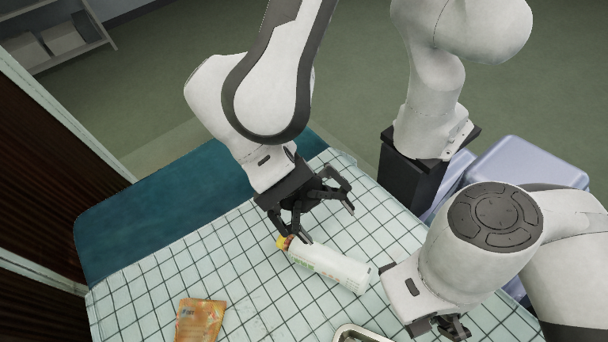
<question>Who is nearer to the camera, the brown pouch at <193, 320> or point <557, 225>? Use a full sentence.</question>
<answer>The nearer to the camera, of the brown pouch at <193, 320> and point <557, 225>, is point <557, 225>.</answer>
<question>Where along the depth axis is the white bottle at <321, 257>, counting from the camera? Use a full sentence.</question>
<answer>The white bottle at <321, 257> sits 62.5cm from the camera.</answer>
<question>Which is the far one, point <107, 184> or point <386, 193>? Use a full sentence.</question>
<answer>Depth comparison of point <107, 184> and point <386, 193>: the farther is point <107, 184>.</answer>
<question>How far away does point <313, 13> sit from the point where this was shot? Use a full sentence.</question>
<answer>The depth of point <313, 13> is 28.8cm.</answer>
